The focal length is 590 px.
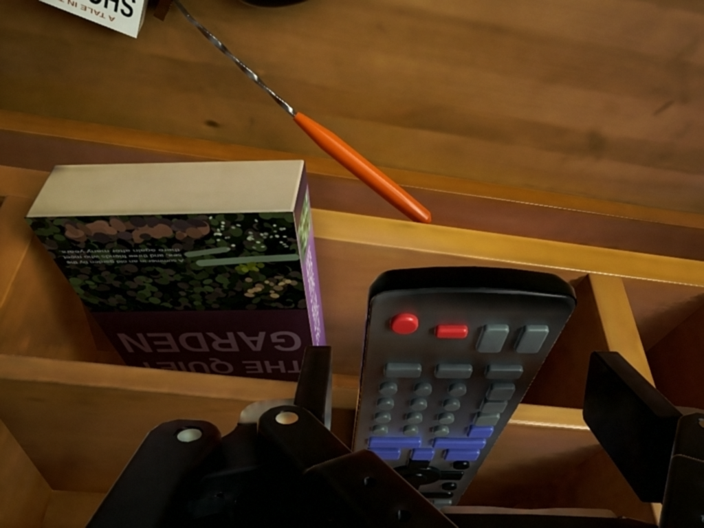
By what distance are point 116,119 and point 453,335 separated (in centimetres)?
35.4

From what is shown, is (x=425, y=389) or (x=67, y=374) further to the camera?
(x=67, y=374)

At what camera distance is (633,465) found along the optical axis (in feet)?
0.44

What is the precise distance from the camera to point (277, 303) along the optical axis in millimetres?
266

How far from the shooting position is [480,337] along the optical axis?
0.493 feet

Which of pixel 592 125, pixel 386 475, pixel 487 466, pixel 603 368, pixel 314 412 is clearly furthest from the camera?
pixel 592 125

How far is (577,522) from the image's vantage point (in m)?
0.09

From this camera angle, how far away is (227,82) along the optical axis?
15.45 inches

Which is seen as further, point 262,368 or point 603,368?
point 262,368

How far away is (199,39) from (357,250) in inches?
7.38

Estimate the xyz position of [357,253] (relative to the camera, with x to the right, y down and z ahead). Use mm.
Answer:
(2, -5, 281)

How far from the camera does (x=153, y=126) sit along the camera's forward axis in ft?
1.39

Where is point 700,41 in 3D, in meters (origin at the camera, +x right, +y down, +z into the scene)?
(0.215, -0.137, 0.362)

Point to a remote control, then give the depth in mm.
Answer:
[425,324], 147 mm

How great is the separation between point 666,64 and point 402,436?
0.31 metres

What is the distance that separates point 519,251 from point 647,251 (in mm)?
272

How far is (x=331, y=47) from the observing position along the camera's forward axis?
370 mm

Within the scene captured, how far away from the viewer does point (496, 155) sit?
439mm
